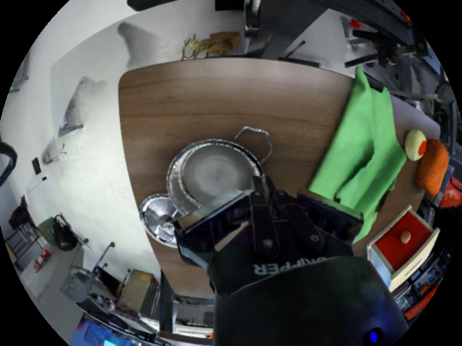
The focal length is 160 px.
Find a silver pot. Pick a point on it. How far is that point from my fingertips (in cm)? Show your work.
Where the fingertips would meet: pixel (259, 183), depth: about 17.2 cm
Silver pot: pixel (212, 169), depth: about 17.9 cm
Ahead = object depth - fingertip depth = 17.9 - 17.2 = 0.7 cm
Right of the fingertips: about -5.1 cm
Down from the fingertips: about -1.6 cm
Straight-line distance = sqrt(ahead^2 + right^2 + down^2) = sqrt(0.7^2 + (-5.1)^2 + (-1.6)^2) = 5.4 cm
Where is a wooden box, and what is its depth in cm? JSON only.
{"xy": [390, 246], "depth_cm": 19.1}
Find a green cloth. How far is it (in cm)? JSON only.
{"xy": [352, 183], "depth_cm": 17.3}
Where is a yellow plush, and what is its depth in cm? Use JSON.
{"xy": [413, 148], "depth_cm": 13.8}
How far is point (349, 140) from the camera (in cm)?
15.4
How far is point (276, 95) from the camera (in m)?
0.15
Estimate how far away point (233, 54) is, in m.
0.69
